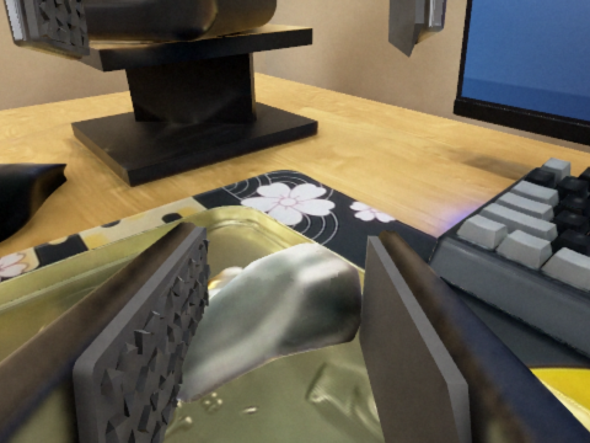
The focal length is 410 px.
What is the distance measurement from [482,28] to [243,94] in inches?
9.56

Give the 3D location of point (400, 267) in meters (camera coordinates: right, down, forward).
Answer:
(0.018, 0.008, 0.069)

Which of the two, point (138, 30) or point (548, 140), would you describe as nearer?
point (138, 30)

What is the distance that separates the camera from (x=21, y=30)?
3.51 inches

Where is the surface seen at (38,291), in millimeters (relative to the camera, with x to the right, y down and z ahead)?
(-146, 40, 231)

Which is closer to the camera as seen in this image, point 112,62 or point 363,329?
point 363,329

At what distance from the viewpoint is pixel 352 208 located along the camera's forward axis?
12.61 inches

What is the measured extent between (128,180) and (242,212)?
0.438ft

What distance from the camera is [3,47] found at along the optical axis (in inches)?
23.16

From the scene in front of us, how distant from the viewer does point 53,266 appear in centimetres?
23.3

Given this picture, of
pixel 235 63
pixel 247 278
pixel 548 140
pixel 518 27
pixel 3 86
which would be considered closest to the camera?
pixel 247 278

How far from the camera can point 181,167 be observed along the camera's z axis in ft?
1.272

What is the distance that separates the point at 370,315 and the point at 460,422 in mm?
41

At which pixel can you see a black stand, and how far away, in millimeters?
[197,126], 468 millimeters

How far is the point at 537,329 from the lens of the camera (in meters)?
0.208

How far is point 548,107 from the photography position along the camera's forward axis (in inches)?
11.74

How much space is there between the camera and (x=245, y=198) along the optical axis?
337mm

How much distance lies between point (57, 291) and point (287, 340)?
0.207 metres
